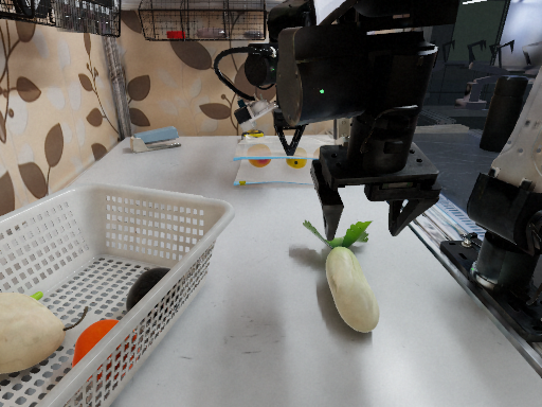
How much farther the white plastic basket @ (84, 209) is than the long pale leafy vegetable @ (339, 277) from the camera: 8.2 centimeters.
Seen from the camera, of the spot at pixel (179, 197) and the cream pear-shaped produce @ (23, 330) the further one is the spot at pixel (179, 197).
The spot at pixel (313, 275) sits 50.2 centimeters from the camera.
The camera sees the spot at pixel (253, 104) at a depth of 72.1 centimeters.
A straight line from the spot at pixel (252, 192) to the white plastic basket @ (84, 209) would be 35.0 centimeters long.
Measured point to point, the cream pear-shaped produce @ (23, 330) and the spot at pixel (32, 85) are 61.6 centimeters apart.
